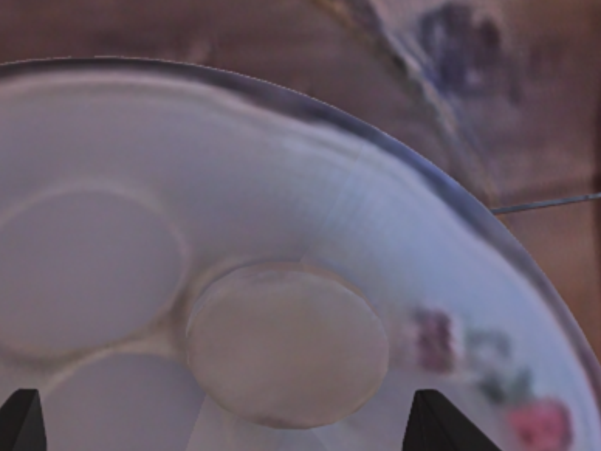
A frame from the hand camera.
Euclidean distance to pixel column 388, row 276 from fingertips	6 cm.
the slice seen at column 299, row 343 separation from fingertips	5 cm.
fingers to pixel column 183, row 134 forward along the approach axis	5 cm.
